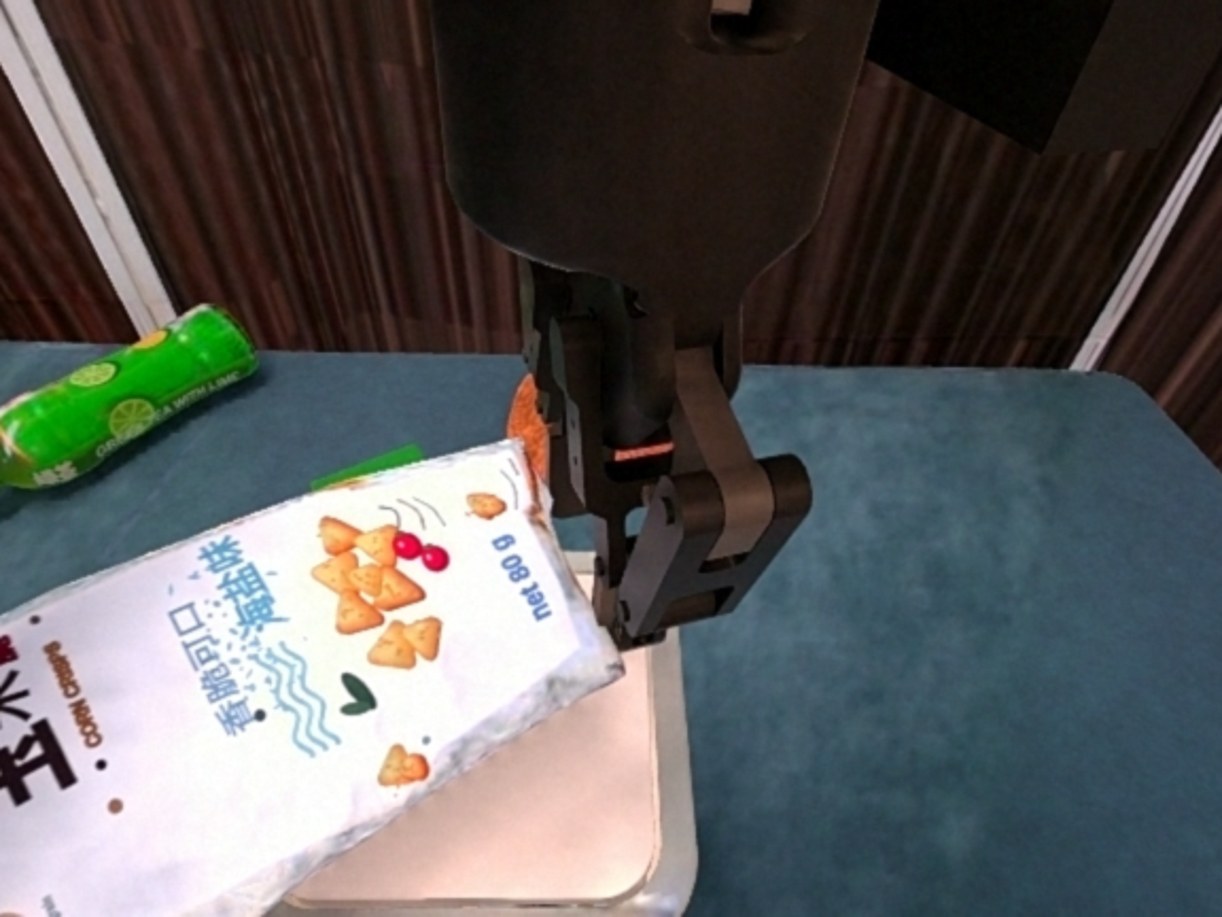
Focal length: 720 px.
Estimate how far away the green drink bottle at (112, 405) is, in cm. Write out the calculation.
True size ≈ 6.5 cm
Opposite edges: (91, 362), (130, 441)
Apparent size = sqrt((130 - 91)^2 + (441 - 362)^2) = 88 px
Distance = focal length * true size / apparent size = 720 * 6.5 / 88 = 53.2 cm
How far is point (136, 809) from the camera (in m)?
0.155
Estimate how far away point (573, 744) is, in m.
0.240
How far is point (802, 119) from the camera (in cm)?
11.0
